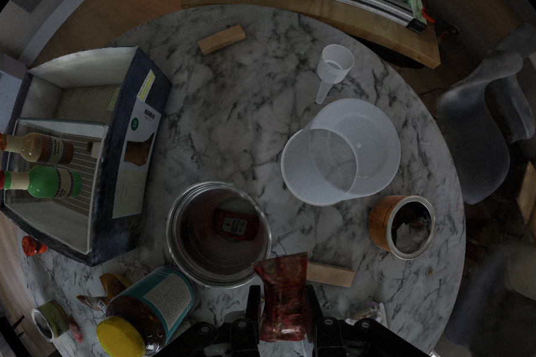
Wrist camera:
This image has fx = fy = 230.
(1) Am I, at my fingertips, closer than 20 inches to the green bottle seen at (43, 187)? Write 1 for yes and 0 for no.
Solution: 1
(2) what sideways move puts the gripper in line with the translucent plastic container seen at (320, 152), in inches?
Solution: right by 1.3 inches
(3) How far forward along the tool axis does the translucent plastic container sit relative to the gripper's fingertips, in inches?
Solution: 1.7 inches
(4) In the wrist camera's image, what's the vertical gap between the translucent plastic container and the gripper's pointing direction, in inches?
Solution: up by 3.8 inches
